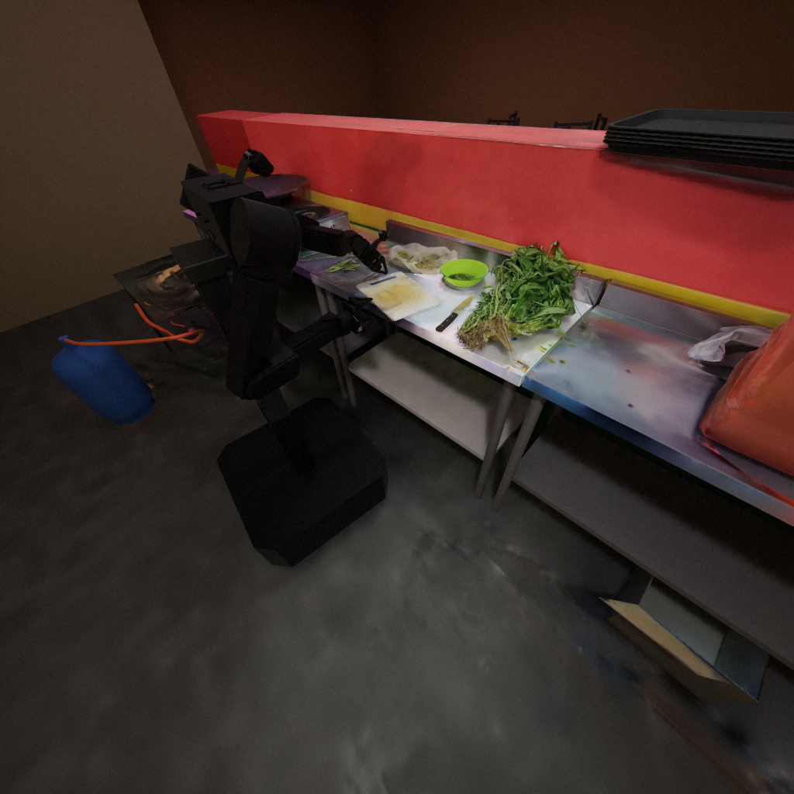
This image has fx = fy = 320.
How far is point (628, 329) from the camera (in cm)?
99.2
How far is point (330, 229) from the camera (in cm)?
111.3
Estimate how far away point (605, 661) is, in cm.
109.7
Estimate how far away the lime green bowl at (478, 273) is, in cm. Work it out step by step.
Actual size ~ 17.4 cm
Opposite edges: (441, 273), (487, 273)
Apparent size = 487 - 441 = 46 px
Distance = focal length * actual size / apparent size = 320 * 17.4 / 46 = 121.0 cm
